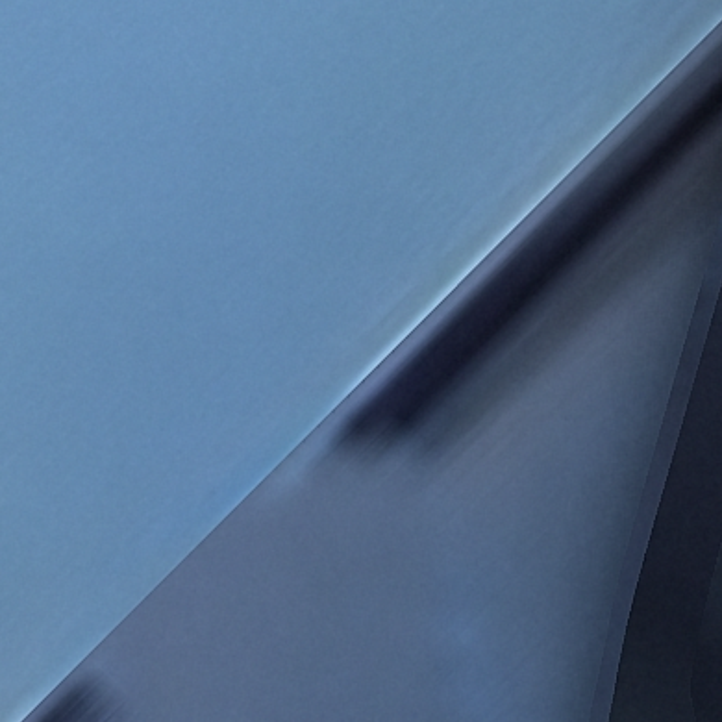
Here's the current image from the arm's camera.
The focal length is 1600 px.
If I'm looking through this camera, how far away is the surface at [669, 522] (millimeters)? That's 129 mm.
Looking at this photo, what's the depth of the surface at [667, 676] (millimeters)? Looks like 132 mm.
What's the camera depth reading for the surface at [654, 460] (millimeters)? Around 132 mm.
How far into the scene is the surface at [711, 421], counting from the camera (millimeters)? It's roughly 127 mm from the lens.
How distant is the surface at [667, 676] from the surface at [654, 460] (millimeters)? I'd say 18 mm.
